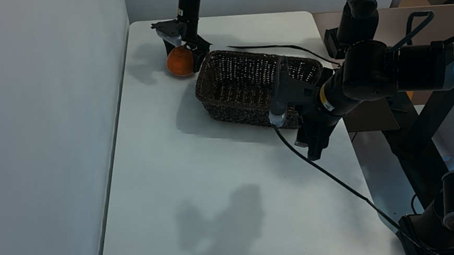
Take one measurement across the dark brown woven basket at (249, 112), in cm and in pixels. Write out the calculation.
True size ≈ 19.2 cm
Opposite edges: (232, 122), (240, 51)
Size in pixels = √((240 − 232)² + (122 − 51)²) = 71 px
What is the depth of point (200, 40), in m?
1.039
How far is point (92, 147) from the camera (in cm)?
80.4
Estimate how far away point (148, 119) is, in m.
1.016
